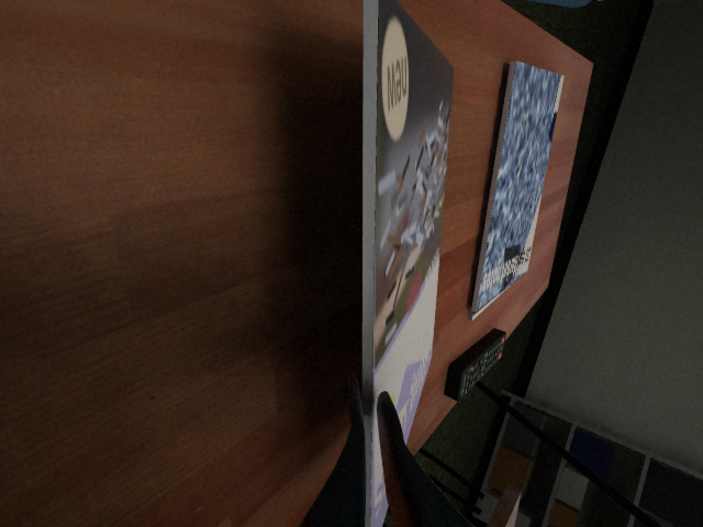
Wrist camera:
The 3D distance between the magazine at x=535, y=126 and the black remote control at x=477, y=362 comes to 29.3 centimeters.
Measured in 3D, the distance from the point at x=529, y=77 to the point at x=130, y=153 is 40.2 centimeters.
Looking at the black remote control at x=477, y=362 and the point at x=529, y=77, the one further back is the black remote control at x=477, y=362.
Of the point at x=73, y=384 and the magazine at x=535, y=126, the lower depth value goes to the point at x=73, y=384.
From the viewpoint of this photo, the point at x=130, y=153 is 12.7 centimeters away.
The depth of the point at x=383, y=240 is 14.3 centimeters.
